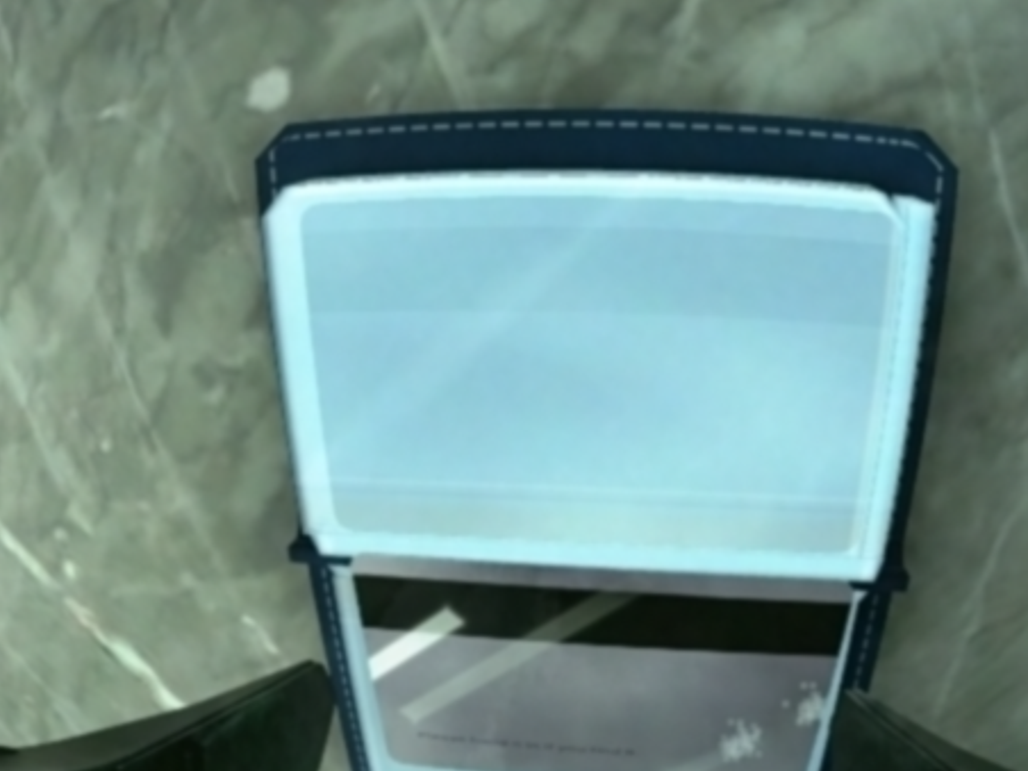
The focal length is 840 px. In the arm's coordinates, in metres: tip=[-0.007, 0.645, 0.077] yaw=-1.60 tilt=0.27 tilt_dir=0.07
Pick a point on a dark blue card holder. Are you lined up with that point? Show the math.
Dark blue card holder: at (785, 324)
Spot straight below the gripper: (579, 647)
Error right in the image ≈ 0.027 m
Error up in the image ≈ 0.061 m
Image right, in the arm's axes = (cos(yaw), sin(yaw)) = (cos(-1.60), sin(-1.60)) = (-0.029, -1.000)
Image up, in the arm's axes = (-sin(yaw), cos(yaw)) = (1.000, -0.029)
Move = error right × image right + error up × image up = 0.027 × (-0.029, -1.000) + 0.061 × (1.000, -0.029) = (0.060, -0.029) m
Goal = tip + move = (-0.007, 0.645) + (0.060, -0.029) = (0.053, 0.616) m
Length of the move = √(0.060² + (-0.029)²) = 0.067 m
Lined up (within 0.02 m)? 0.067 ≥ 0.02, so no
